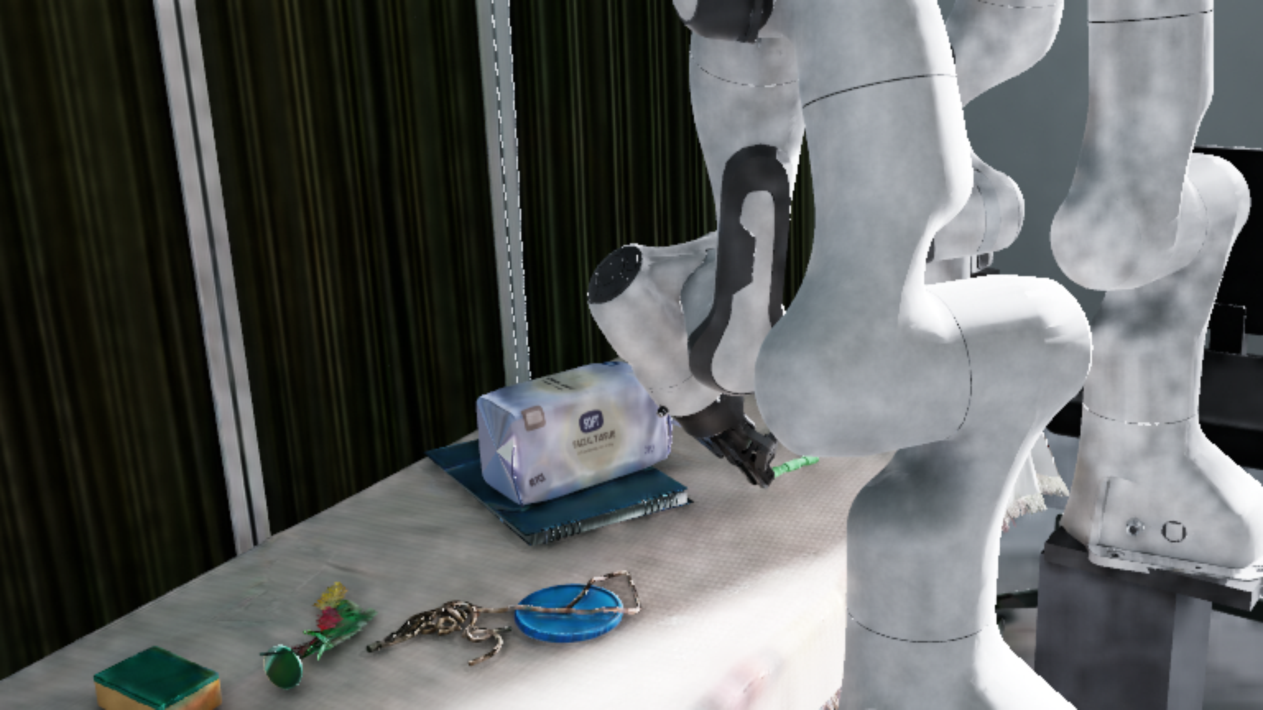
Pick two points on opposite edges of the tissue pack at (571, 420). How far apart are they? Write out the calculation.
Real size ≈ 14.0 cm
Edges: (558, 373), (591, 486)
Apparent size = √((591 − 558)² + (486 − 373)²) = 118 px
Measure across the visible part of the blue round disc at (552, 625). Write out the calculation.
Real size ≈ 9.4 cm
Edges: (516, 625), (614, 627)
Apparent size = √((614 − 516)² + (627 − 625)²) = 98 px
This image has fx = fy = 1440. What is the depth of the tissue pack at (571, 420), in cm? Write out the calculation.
Depth = focal length × real size / apparent size = 1440 × 14.0 / 118 = 170.8 cm
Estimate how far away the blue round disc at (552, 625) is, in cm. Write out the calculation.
Depth = focal length × real size / apparent size = 1440 × 9.4 / 98 = 138.1 cm
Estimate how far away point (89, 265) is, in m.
1.631
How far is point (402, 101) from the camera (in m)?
1.982
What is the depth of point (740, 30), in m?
1.058
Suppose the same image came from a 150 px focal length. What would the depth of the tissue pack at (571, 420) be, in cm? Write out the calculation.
Depth = focal length × real size / apparent size = 150 × 14.0 / 118 = 17.8 cm
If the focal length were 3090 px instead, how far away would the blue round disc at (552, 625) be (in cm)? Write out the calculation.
Depth = focal length × real size / apparent size = 3090 × 9.4 / 98 = 296.4 cm
